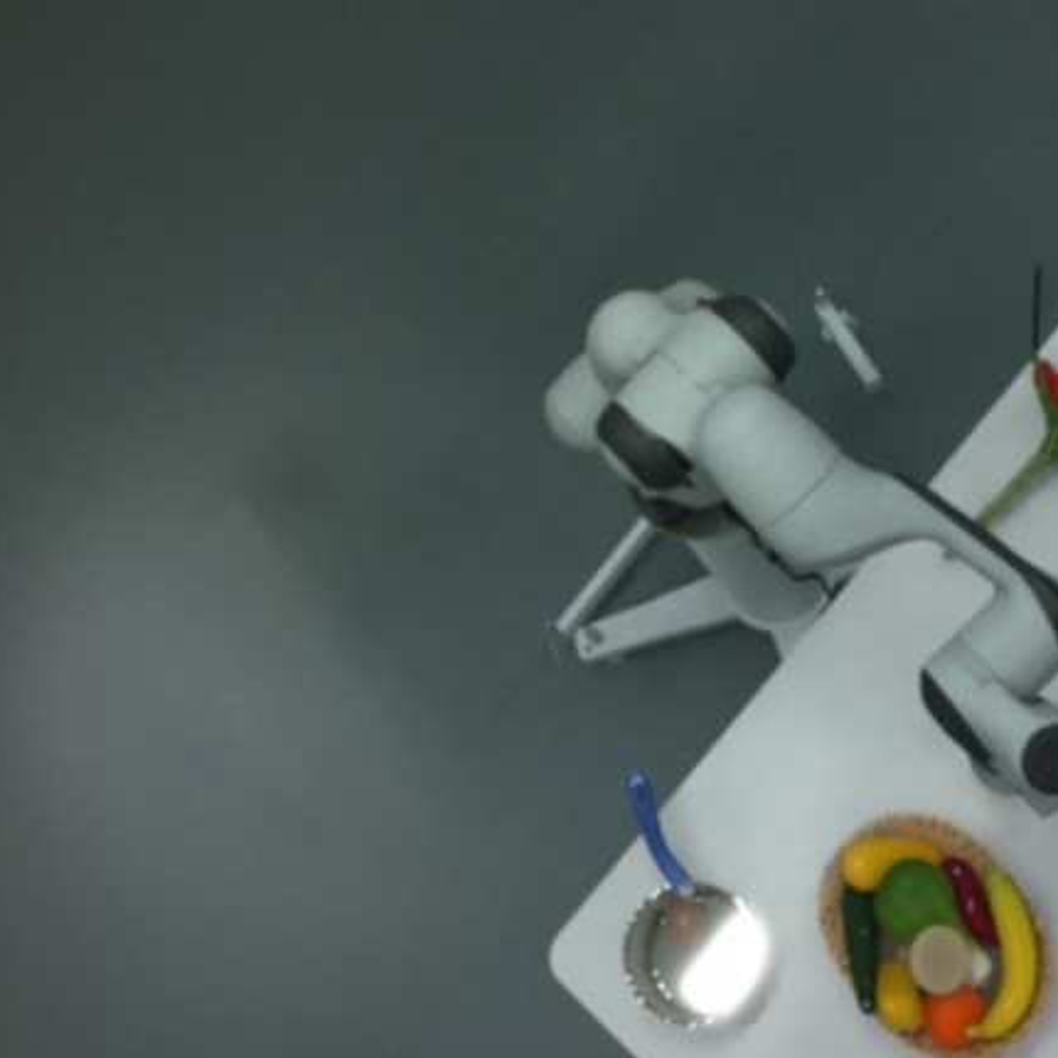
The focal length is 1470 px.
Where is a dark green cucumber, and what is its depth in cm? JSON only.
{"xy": [867, 978], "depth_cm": 174.1}
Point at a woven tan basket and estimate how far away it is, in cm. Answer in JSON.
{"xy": [948, 842], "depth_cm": 182.7}
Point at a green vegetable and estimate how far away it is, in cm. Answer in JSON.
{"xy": [911, 896], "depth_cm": 174.4}
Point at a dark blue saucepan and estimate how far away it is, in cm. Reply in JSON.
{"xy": [709, 997], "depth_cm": 184.3}
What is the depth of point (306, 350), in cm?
312.7
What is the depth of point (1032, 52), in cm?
300.0
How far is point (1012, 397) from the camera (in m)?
2.00
